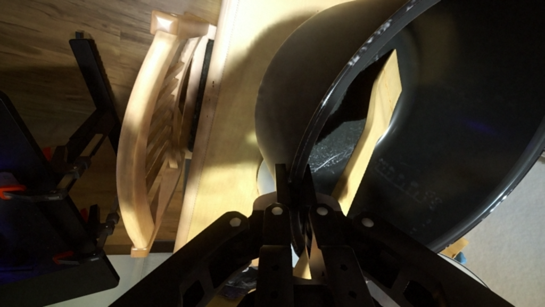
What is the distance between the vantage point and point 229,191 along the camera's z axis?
59.0 cm

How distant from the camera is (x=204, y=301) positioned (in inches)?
3.74

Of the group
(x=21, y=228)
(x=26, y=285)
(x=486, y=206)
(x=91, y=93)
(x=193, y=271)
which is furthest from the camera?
(x=91, y=93)

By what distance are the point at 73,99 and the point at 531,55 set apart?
4.651 feet

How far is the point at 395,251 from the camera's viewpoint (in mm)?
90

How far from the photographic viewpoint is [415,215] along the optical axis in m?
0.257

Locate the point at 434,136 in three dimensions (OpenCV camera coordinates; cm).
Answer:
(19.0, -2.0, 27.6)

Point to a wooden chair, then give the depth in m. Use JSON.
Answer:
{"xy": [142, 230], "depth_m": 0.464}

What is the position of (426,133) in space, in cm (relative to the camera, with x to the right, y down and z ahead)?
(18.6, -2.4, 28.4)

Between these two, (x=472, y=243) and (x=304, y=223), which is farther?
(x=472, y=243)

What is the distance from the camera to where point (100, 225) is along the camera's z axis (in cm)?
64.3

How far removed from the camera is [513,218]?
703 millimetres

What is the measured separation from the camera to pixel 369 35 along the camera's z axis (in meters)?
0.115

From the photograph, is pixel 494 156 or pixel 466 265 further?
pixel 466 265

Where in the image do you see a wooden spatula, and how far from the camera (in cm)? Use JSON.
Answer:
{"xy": [354, 169], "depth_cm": 18.9}

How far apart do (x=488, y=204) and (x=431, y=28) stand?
176 mm

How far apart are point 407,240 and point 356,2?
0.532 feet

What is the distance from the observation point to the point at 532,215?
66.8cm
